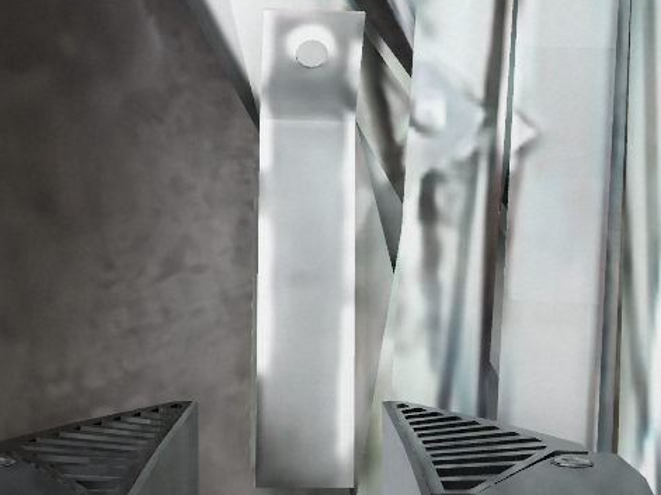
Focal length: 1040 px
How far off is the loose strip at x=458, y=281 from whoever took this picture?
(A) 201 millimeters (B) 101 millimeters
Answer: A
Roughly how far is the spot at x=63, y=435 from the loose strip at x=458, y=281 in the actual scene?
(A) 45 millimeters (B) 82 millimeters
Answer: B
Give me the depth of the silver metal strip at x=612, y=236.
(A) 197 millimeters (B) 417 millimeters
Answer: A
